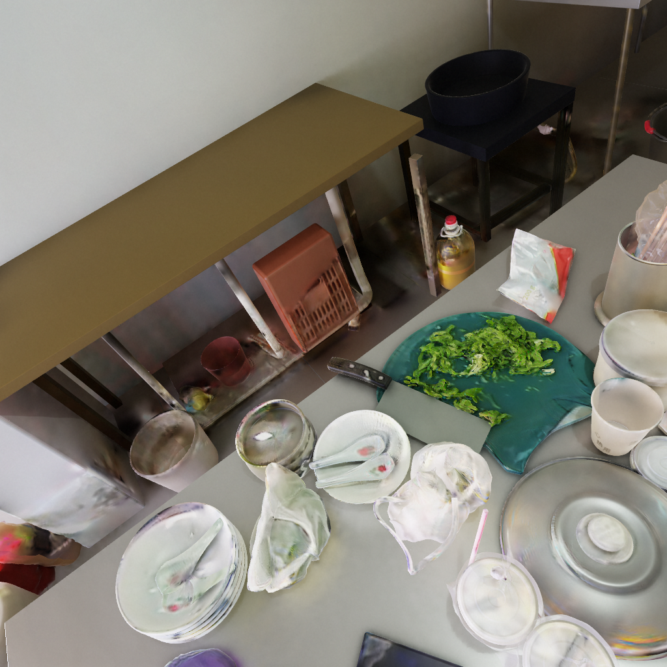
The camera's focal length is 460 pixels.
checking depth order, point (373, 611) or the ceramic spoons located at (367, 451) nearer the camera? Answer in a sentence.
Looking at point (373, 611) and the ceramic spoons located at (367, 451), what sits nearer the lens is point (373, 611).
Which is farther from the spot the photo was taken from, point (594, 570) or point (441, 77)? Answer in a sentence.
For point (594, 570) versus point (441, 77), the deeper object is point (441, 77).
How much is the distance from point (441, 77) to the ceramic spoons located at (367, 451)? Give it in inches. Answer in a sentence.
The Euclidean distance from point (441, 77) to the ceramic spoons located at (367, 451) measures 64.5 in.
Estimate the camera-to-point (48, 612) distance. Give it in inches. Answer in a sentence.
The camera is separated from point (48, 612) by 28.4 in.
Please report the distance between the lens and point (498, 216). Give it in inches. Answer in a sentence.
Point (498, 216) sits 75.7 in from the camera.
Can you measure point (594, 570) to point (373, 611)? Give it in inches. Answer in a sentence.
Taking depth into account, point (594, 570) and point (373, 611) are 10.8 in apart.
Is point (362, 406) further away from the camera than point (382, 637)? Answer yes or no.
Yes.
